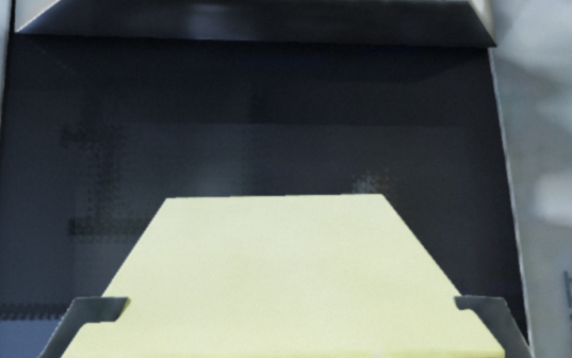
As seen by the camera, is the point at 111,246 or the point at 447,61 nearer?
the point at 111,246

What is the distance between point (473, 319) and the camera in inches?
5.50

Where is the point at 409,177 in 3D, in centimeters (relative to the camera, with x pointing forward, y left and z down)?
(43.2, -4.5, -0.1)

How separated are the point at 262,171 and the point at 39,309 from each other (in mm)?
92

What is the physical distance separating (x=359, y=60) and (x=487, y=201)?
7.2 cm

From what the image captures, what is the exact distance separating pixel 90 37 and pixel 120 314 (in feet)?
0.98

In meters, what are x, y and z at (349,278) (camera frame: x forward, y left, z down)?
(0.165, -0.009, 0.014)

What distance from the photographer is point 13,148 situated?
1.346 feet

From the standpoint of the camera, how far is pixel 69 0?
407 millimetres

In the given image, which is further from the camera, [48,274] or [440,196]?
[440,196]

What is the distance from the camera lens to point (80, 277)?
0.40 meters

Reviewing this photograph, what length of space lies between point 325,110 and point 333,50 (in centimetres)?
2.6

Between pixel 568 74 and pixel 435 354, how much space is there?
0.35m

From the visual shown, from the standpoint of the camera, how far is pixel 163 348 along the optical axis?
0.423 feet

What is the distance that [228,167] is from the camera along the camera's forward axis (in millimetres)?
421

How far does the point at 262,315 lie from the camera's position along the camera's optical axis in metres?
0.14

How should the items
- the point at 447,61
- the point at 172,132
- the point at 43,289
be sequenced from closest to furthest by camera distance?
the point at 43,289 → the point at 172,132 → the point at 447,61

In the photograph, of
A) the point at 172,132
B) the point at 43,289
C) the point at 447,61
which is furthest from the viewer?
the point at 447,61

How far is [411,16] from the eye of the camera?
0.43 metres

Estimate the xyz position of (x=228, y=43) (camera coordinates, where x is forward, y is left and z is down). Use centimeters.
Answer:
(44.0, 2.2, -5.1)

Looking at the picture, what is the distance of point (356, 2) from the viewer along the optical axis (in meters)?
0.42

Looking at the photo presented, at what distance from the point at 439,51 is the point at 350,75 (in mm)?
38

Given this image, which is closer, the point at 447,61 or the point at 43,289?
the point at 43,289
